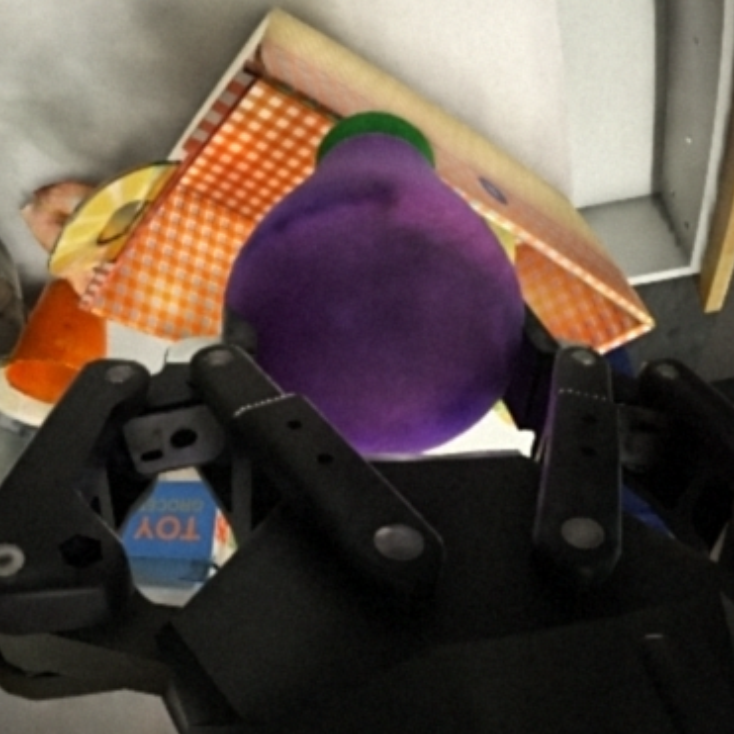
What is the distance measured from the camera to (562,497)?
0.295ft

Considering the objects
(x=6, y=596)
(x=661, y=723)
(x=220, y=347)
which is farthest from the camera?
(x=220, y=347)

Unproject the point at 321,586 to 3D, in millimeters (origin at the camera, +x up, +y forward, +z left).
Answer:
(-28, 80, 5)

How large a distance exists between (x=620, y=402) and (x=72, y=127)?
330 mm

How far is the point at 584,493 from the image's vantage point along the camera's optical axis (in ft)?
0.298

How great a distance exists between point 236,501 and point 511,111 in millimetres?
302

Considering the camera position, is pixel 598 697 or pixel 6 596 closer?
pixel 598 697

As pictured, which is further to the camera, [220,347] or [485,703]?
[220,347]

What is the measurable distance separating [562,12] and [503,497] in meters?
0.476

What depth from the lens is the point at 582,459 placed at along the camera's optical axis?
0.098 metres

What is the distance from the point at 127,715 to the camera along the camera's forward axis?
85.2 cm

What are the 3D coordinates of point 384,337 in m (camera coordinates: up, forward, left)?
(0.006, 0.131, -0.004)

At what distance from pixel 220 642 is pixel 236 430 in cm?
4.0

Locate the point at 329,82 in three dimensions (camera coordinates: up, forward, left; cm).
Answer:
(11.1, 24.2, 1.2)

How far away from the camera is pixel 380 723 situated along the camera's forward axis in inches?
1.84

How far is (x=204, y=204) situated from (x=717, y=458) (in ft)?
1.089

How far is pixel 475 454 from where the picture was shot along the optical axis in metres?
0.109

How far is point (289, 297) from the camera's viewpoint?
0.436ft

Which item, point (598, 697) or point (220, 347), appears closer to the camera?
point (598, 697)

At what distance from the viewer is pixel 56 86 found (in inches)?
11.99

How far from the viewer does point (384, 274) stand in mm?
129

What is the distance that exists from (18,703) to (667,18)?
0.964m

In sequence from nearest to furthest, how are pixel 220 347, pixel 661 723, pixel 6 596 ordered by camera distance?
pixel 661 723 < pixel 6 596 < pixel 220 347
